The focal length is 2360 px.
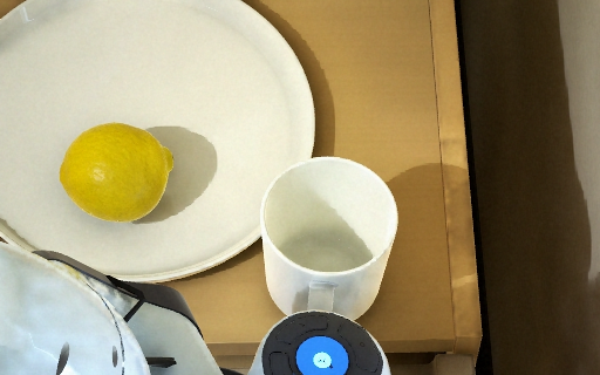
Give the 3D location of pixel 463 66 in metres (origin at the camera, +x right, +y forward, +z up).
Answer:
(0.173, 2.498, 0.128)

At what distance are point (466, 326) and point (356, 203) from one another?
4.58 inches

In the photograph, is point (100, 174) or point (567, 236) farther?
point (567, 236)

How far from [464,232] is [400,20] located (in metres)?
0.189

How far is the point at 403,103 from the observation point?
68.57 inches

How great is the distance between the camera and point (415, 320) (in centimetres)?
165.1

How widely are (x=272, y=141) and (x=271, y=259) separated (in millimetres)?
156

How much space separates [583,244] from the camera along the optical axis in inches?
71.59

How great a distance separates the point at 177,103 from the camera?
5.664 feet

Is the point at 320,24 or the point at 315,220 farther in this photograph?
the point at 320,24

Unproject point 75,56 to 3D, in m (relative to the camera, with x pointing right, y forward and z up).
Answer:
(-0.166, 1.744, 0.096)

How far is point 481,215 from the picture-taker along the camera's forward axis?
7.845 feet

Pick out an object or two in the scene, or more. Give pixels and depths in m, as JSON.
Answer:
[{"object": "white mug", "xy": [343, 249], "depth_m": 1.668}, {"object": "yellow fruit", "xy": [136, 177], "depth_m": 1.629}]

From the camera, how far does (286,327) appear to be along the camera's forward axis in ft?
4.425

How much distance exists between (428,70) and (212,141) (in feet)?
0.569

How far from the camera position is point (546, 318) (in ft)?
6.536

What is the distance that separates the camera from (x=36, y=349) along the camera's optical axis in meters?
1.062

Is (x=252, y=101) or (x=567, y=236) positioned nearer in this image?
(x=252, y=101)
